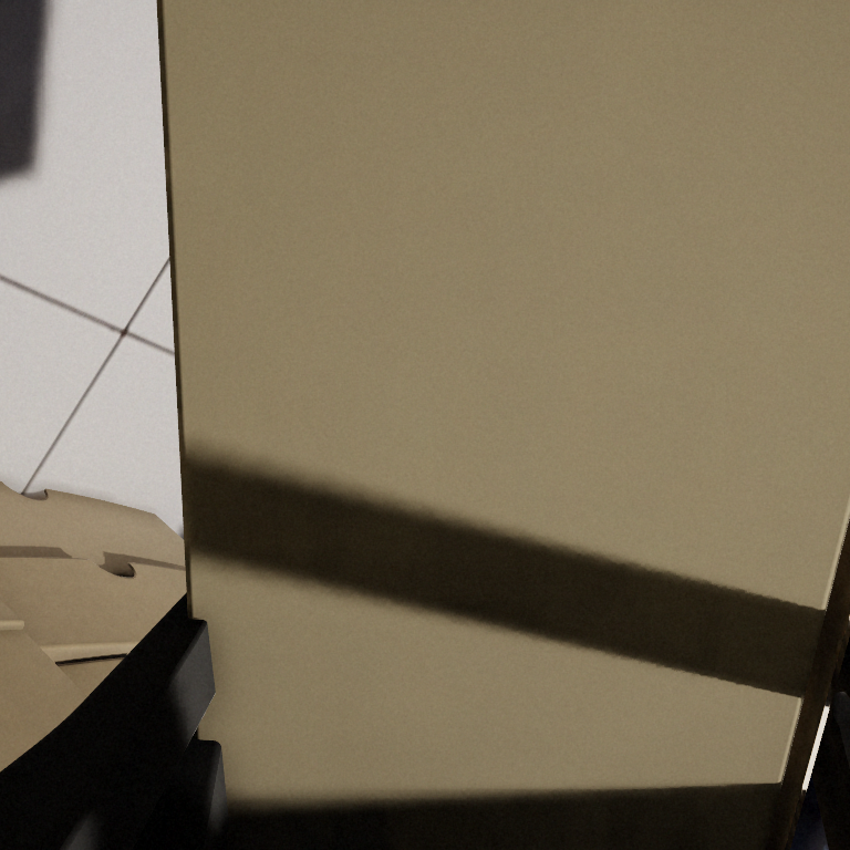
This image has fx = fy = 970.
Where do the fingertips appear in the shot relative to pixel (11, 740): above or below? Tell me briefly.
The fingertips appear above pixel (11, 740) in the shot.
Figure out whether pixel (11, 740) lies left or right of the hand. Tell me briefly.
Looks like left.
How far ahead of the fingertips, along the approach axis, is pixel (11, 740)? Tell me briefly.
Around 8.0 centimetres to go.
